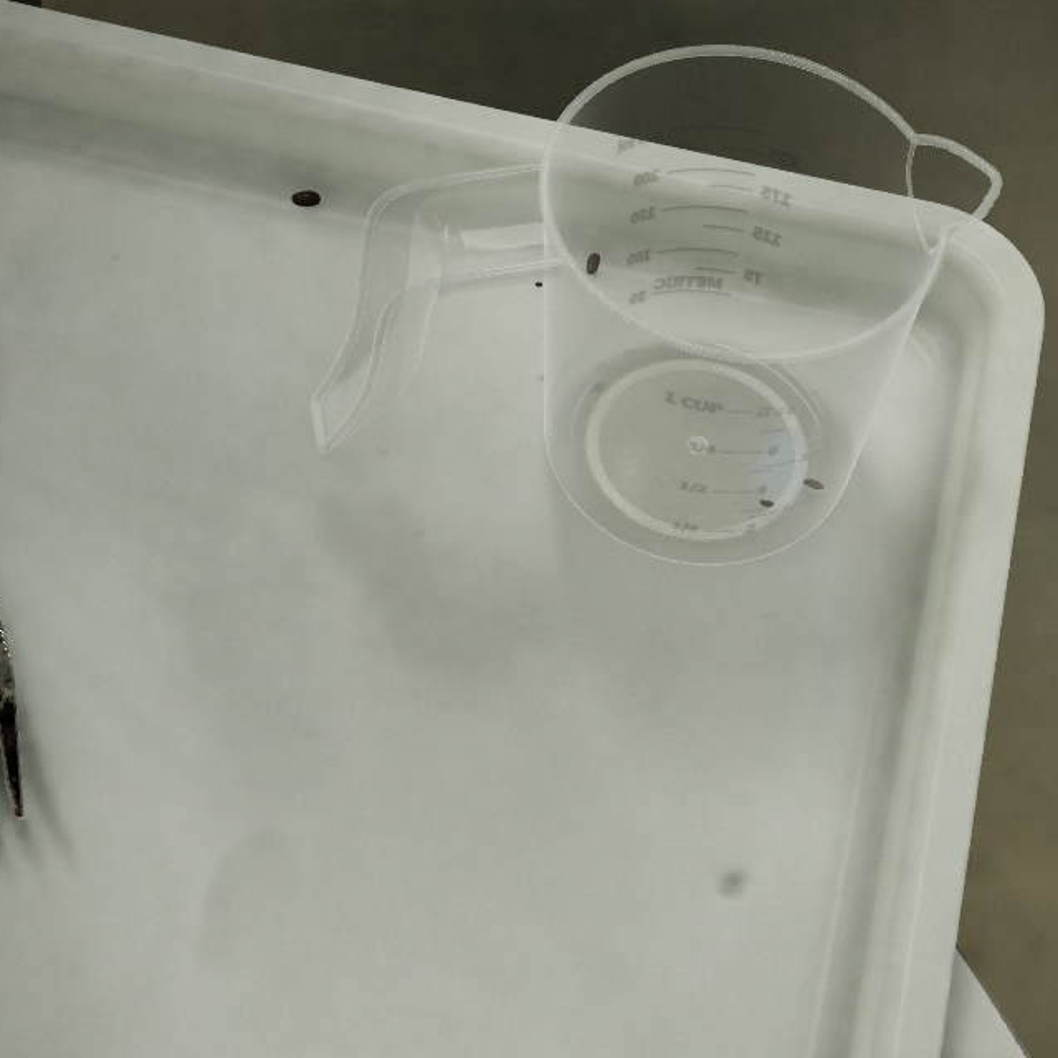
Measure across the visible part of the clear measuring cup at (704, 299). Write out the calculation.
Actual size: about 10.7 cm
Endpoints: (380, 198), (897, 360)
Apparent size = sqrt((897 - 380)^2 + (360 - 198)^2) = 542 px
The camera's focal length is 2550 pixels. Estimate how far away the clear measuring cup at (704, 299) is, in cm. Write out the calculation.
Depth = focal length * actual size / apparent size = 2550 * 10.7 / 542 = 50.3 cm
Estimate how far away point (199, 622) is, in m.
0.53
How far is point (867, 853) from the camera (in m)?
0.52
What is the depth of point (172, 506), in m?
0.55
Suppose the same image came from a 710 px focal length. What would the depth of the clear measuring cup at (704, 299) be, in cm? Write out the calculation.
Depth = focal length * actual size / apparent size = 710 * 10.7 / 542 = 14.0 cm
